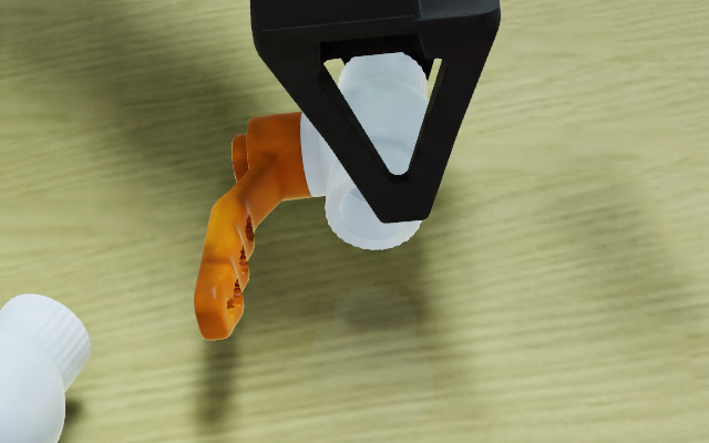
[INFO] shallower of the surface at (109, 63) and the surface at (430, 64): surface at (430, 64)
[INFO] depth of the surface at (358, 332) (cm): 62
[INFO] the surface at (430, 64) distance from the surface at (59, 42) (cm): 18
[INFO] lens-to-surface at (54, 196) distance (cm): 67
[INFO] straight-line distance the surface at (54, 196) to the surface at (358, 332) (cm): 12
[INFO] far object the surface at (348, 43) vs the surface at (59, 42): surface at (59, 42)
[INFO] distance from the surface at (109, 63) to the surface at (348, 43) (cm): 22
